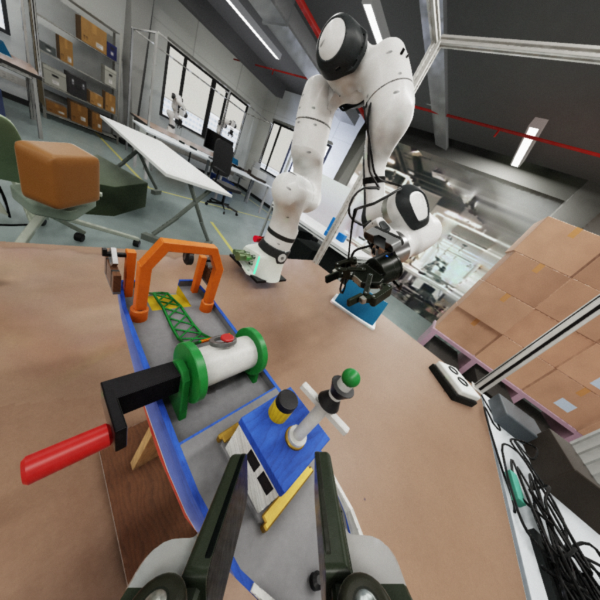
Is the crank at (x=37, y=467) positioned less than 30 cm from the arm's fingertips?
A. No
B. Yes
B

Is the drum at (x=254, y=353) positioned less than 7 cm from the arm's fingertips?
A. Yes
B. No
B

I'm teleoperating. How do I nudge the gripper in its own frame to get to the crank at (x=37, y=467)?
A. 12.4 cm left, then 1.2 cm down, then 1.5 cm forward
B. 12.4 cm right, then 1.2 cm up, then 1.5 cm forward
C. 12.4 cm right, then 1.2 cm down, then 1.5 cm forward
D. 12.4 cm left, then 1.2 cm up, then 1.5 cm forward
A

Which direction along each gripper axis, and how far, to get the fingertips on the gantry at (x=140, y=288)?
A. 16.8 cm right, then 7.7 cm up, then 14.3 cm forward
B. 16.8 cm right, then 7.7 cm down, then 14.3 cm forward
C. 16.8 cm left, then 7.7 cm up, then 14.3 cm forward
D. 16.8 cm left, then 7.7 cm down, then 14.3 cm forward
C

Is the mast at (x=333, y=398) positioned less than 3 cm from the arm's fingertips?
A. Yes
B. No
B

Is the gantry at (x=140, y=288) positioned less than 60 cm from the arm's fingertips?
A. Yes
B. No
A

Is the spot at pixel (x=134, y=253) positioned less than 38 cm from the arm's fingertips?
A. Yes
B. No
A

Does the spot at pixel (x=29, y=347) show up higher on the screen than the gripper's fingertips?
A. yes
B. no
A

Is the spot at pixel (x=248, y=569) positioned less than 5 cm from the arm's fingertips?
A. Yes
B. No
B

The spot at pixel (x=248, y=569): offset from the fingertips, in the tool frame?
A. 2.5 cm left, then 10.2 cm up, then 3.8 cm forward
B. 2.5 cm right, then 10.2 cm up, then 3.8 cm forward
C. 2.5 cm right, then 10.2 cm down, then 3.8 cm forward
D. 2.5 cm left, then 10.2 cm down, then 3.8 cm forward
D

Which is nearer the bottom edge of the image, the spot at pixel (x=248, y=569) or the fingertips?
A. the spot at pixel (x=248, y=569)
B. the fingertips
A

